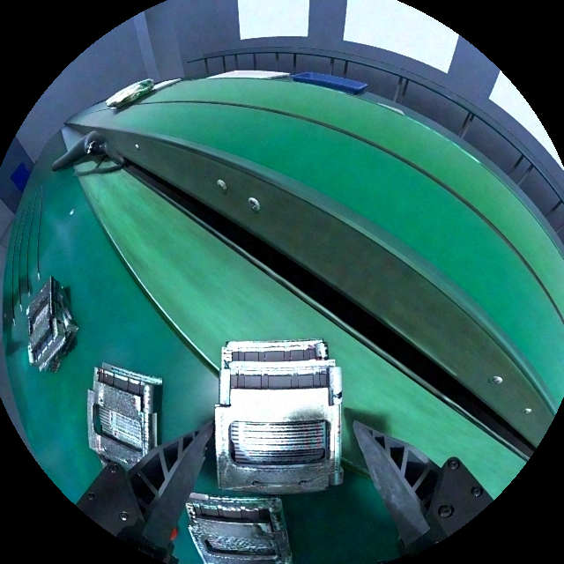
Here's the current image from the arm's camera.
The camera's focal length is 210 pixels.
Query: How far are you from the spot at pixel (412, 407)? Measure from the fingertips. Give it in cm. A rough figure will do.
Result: 11 cm
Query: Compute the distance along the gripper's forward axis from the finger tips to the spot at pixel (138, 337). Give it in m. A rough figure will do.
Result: 0.06 m
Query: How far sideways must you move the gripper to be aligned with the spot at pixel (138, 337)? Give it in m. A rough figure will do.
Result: left 0.13 m
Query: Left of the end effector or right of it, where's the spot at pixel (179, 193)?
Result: left
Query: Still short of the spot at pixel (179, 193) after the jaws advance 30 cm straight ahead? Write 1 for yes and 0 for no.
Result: 0
